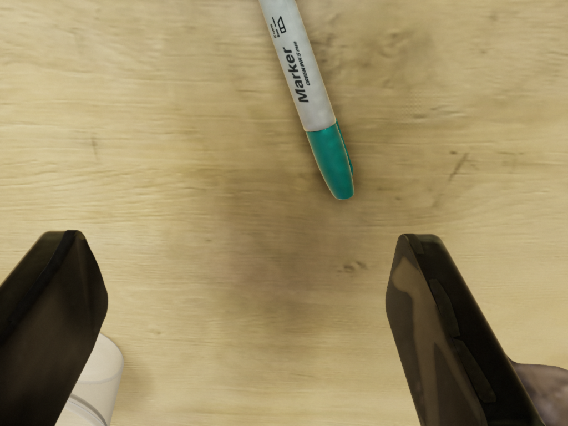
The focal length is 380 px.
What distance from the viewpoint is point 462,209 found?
0.892 feet

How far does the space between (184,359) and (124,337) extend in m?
0.059

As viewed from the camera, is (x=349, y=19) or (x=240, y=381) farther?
(x=240, y=381)

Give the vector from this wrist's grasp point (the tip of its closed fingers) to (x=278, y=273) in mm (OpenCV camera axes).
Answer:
(4, 40, 222)

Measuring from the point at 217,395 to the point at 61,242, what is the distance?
0.371 m

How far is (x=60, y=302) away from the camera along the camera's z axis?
6.4 centimetres

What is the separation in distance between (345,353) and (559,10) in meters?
0.296

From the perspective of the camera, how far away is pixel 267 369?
14.45 inches

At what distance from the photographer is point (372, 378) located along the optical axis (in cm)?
37.2

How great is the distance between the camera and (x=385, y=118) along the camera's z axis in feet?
0.782

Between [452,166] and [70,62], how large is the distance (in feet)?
0.807

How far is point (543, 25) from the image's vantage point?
210mm

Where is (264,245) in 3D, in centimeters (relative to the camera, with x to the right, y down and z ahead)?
(-1.5, 2.5, 29.0)

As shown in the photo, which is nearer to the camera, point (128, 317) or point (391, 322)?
point (391, 322)

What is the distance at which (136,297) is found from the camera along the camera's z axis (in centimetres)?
32.0

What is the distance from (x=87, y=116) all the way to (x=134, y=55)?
51 millimetres

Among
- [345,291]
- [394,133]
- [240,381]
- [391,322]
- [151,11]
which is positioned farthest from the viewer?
[240,381]

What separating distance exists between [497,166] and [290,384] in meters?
0.273

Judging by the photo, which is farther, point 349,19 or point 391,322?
point 349,19

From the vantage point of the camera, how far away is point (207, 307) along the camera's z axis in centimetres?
32.5

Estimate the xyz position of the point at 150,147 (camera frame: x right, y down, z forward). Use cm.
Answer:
(-8.7, -4.3, 25.0)

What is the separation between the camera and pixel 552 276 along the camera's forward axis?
0.994ft

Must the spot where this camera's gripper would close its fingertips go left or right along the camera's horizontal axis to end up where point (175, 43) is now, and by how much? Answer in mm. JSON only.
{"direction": "left", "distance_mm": 54}

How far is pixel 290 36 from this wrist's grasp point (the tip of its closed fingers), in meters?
0.152

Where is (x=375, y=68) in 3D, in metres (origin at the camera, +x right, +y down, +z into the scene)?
(0.053, -0.084, 0.223)

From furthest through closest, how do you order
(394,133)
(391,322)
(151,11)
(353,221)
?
(353,221) → (394,133) → (151,11) → (391,322)

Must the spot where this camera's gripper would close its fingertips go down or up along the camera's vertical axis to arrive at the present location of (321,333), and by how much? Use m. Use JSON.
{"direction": "down", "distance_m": 0.098}
